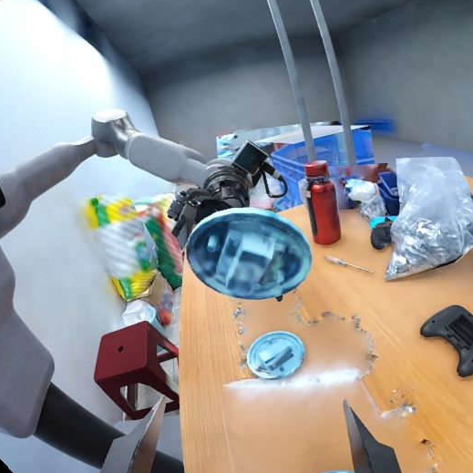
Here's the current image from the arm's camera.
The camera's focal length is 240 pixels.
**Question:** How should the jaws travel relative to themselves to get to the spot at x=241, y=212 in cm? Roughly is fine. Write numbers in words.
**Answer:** one centimetre to the left / seven centimetres up / seven centimetres forward

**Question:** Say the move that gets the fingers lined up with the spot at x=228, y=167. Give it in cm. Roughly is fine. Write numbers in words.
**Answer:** five centimetres to the left / nine centimetres up

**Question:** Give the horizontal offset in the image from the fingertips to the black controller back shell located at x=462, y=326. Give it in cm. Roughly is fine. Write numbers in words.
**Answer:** thirty centimetres to the right

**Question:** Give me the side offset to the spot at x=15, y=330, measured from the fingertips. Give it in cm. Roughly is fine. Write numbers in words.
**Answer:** forty centimetres to the left

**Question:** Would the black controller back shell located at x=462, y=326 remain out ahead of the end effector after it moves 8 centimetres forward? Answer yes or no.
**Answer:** yes

